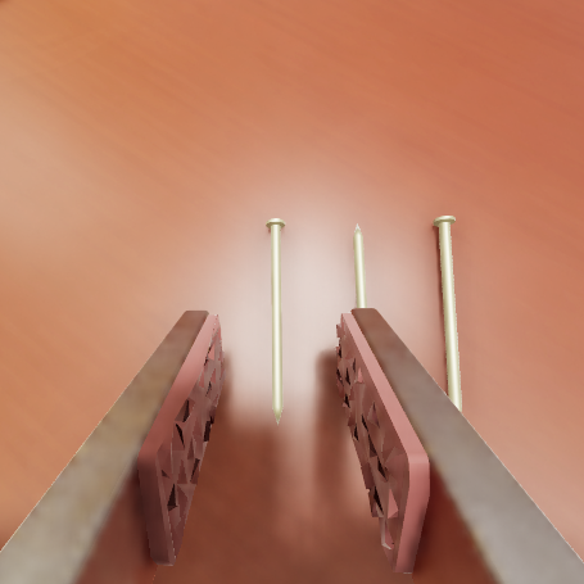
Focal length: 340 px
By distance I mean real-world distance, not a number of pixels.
Determine the distance from the spot at 279,380 to the spot at 438,456.
0.064 metres
Guess how far the spot at 544,579 is from the lens.
0.025 metres
Give the depth of the nail near 277,398 relative to the camera.
0.094 metres
Let me know the depth of the spot at 279,380.
0.095 metres
How far from the camera would you say the spot at 438,456 is?
0.035 metres
is the camera less than 0.047 metres away from the spot at 443,576
(yes/no)
yes
the spot at 447,308 vs the spot at 403,507, which is further away
the spot at 447,308
Is distance camera to the spot at 362,376 smaller than 0.1 metres? (yes/no)
yes
